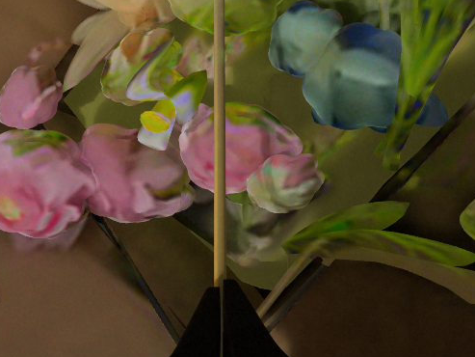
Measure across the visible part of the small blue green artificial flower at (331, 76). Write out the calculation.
Real size ≈ 3.6 cm
Edges: (321, 124), (342, 27)
Apparent size = √((342 - 321)² + (124 - 27)²) = 99 px
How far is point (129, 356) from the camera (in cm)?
16.2
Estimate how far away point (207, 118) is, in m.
0.148
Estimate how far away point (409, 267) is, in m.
0.120
